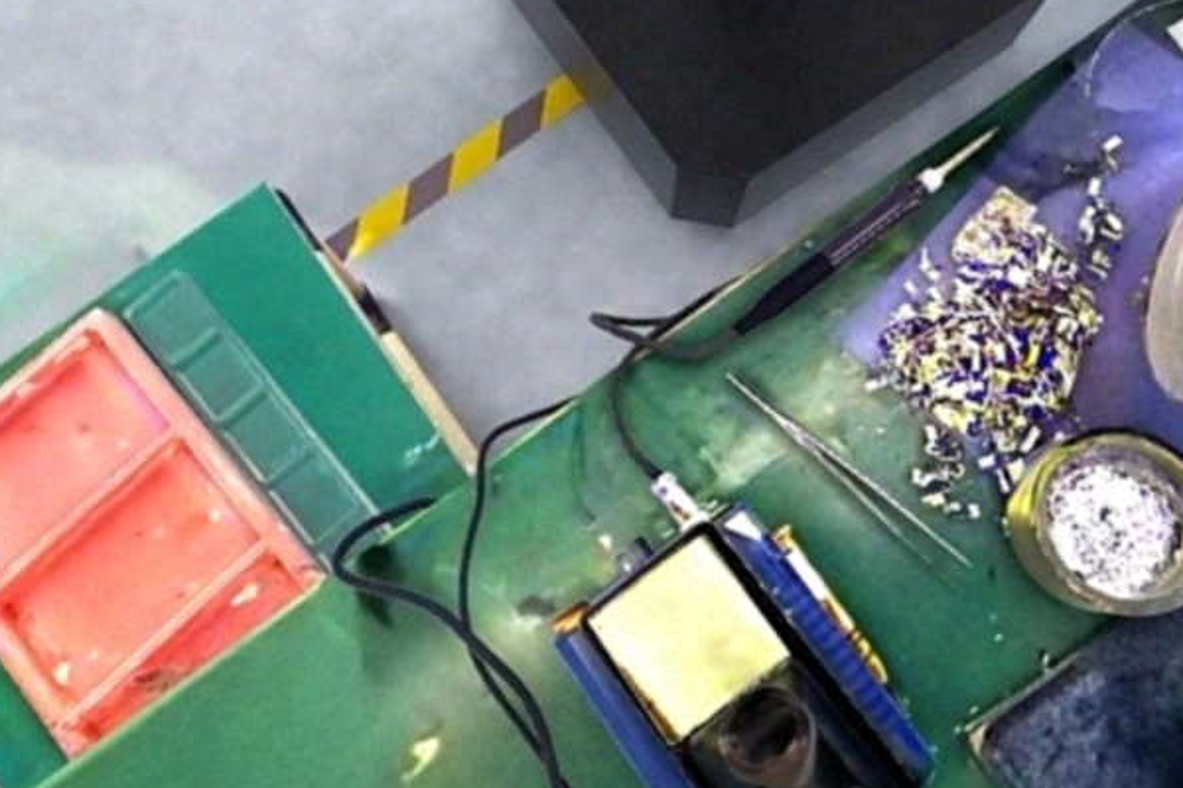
More than 5 cm wide: is that true of the yellow sponge at pixel <702, 655>? Answer in JSON.
=> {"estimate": true}
Tell me the distance from the camera to the blue mat at pixel <1103, 391>. Give it in cm. Answer in JSON.
=> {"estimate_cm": 67.4}
What's the z-distance of the iron holder from the camera, in cm? Answer in JSON.
=> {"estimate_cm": 48.4}
Distance between the iron holder at pixel <762, 745> and the clear tray at pixel <257, 418> please
Give it in cm. Answer in JSON.
=> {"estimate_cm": 66.6}
